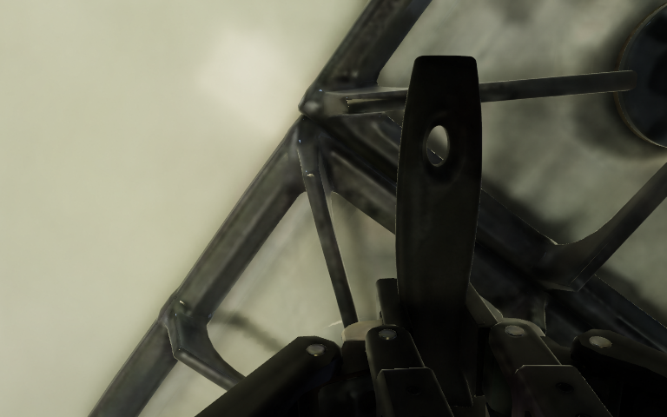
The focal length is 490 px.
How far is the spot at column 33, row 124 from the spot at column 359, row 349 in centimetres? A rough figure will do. 18 centimeters.
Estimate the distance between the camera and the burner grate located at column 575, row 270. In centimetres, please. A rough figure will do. 20 centimeters.
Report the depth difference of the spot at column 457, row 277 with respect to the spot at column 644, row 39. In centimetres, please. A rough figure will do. -7 centimeters.
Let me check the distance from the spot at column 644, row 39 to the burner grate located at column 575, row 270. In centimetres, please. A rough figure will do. 10 centimeters.
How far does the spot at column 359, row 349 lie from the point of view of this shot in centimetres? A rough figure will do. 13 centimeters.
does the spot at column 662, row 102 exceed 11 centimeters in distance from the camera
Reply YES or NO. YES.
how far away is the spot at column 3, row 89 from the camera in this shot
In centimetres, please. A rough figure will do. 21 centimeters.
